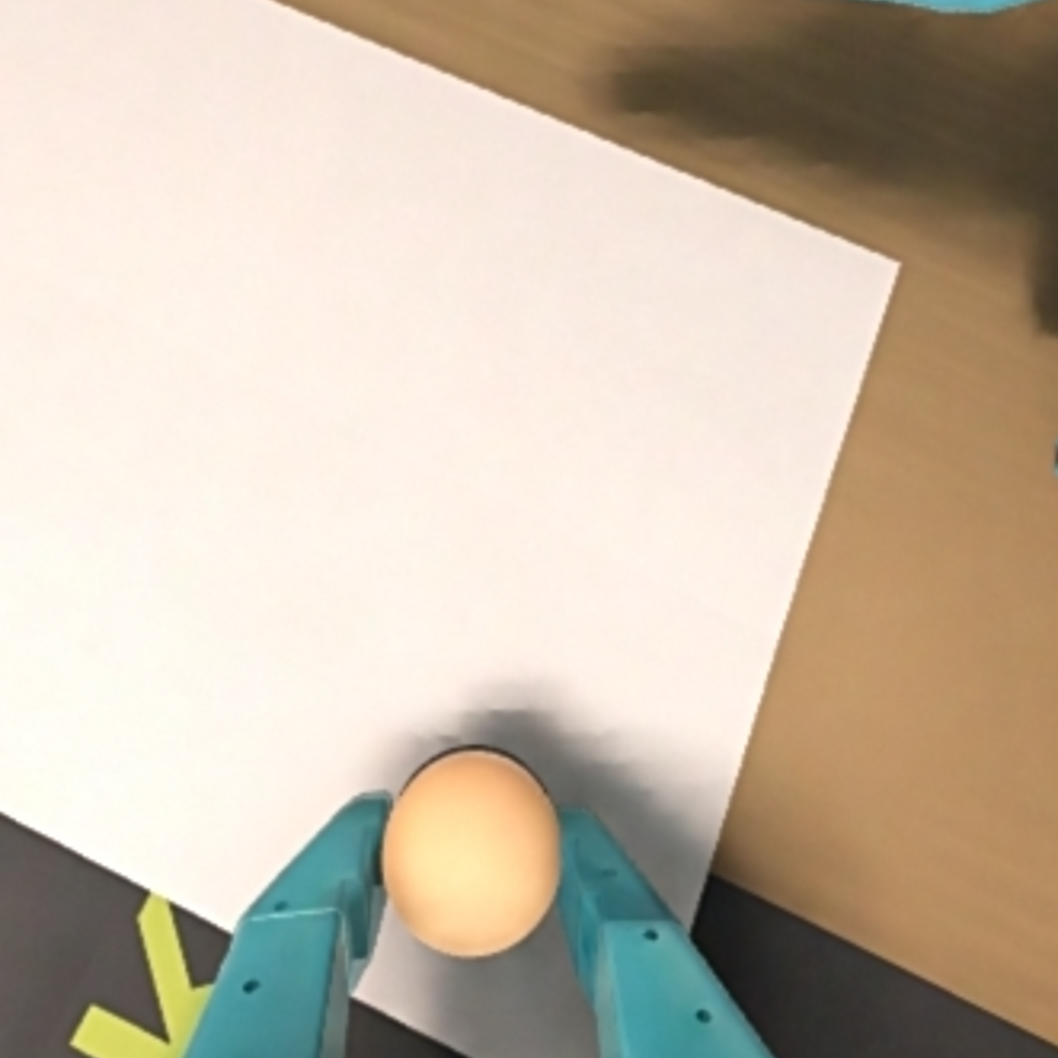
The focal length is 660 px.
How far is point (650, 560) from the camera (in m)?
0.155
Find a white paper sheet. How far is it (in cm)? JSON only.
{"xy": [544, 404], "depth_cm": 16.3}
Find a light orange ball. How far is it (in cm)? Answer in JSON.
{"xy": [465, 855], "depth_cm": 8.2}
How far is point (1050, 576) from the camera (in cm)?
15.9
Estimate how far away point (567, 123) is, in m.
0.186
